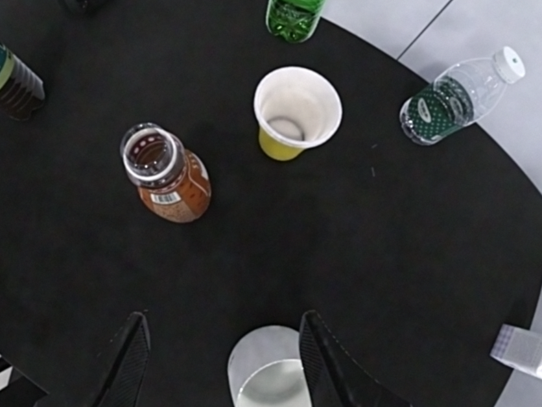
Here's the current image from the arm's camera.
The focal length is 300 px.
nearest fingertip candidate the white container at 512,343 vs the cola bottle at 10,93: the cola bottle
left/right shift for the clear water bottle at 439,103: right 21 cm
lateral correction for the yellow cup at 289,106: right 6 cm
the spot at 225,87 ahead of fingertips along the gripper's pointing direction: 26 cm
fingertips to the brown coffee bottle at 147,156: left 6 cm, up 6 cm, forward 10 cm
